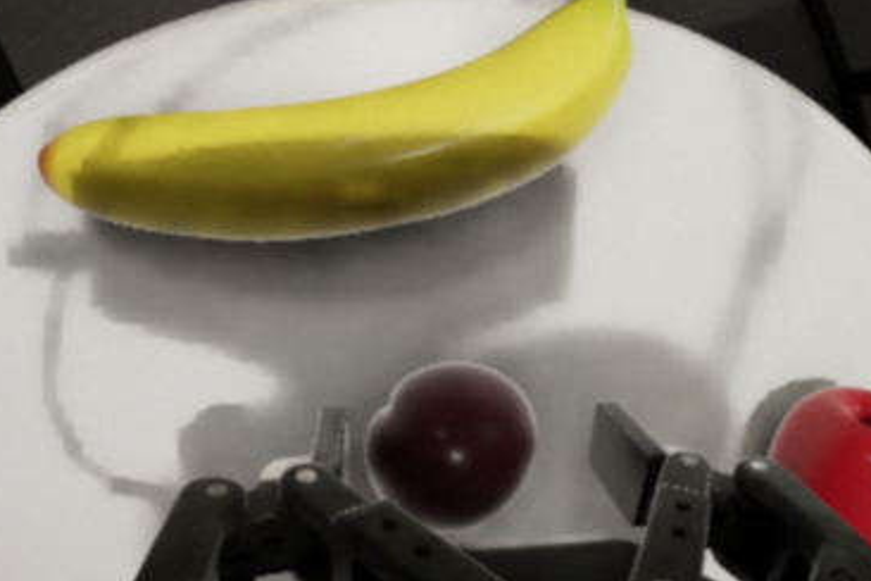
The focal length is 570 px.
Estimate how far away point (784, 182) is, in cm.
16.2
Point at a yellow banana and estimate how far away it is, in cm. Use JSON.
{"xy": [310, 191], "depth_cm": 12.9}
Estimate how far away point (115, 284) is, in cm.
17.1
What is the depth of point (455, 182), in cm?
13.2
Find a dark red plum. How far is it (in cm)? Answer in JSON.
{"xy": [441, 446], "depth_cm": 13.9}
